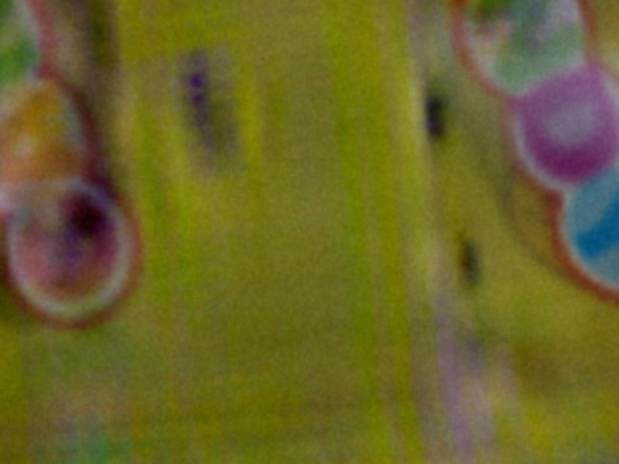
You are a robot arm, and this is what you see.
The surface at [516, 52] appears at a camera distance of 2.8 inches.
The surface at [14, 36] is at a depth of 2.8 inches.
The surface at [169, 231] has a depth from the camera of 2.8 inches.
From the viewpoint of this photo, the surface at [483, 62] is 2.8 inches away.
